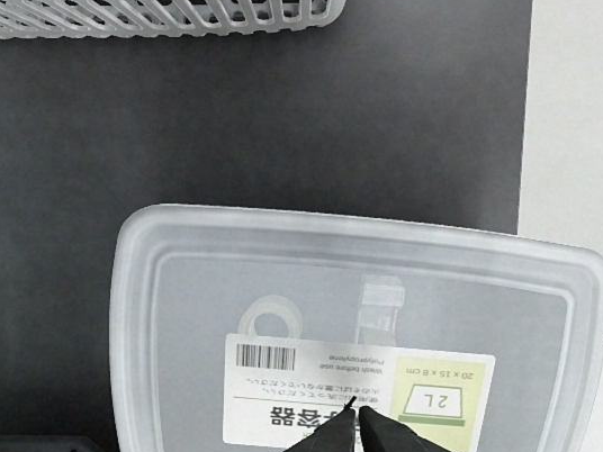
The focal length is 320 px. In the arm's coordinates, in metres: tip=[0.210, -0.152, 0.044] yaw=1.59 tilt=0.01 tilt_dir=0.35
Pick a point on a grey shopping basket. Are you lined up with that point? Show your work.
Grey shopping basket: pixel (273, 8)
Where the gripper would land: (355, 401)
Error right in the image ≈ -0.039 m
Error up in the image ≈ 0.184 m
Image right, in the arm's axes = (cos(yaw), sin(yaw)) = (cos(1.59), sin(1.59)) = (-0.019, 1.000)
Image up, in the arm's axes = (-sin(yaw), cos(yaw)) = (-1.000, -0.019)
Move = error right · image right + error up · image up = -0.039 · (-0.019, 1.000) + 0.184 · (-1.000, -0.019) = (-0.183, -0.042) m
New position = tip + move = (0.210, -0.152) + (-0.183, -0.042) = (0.027, -0.194) m
Length of the move = √((-0.183)² + (-0.042)²) = 0.188 m
Lined up (within 0.02 m)? 0.188 ≥ 0.02, so no
